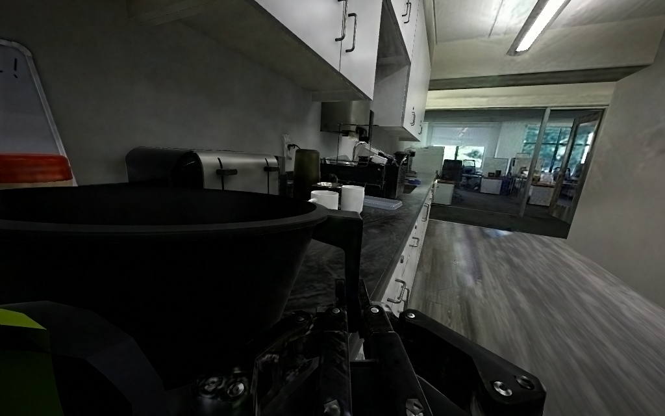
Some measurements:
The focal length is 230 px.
Operator: Looking at this photo, what's the depth of pixel [86, 285]? Round it.
Robot: It's roughly 0.07 meters from the lens.
Operator: From this vantage point, how far off is pixel [167, 162]? Round it.
Robot: The depth is 0.44 meters.
Operator: Give me the range from the camera to the black dish rack near [367, 179]. Round it.
Robot: I'd say 1.10 meters.
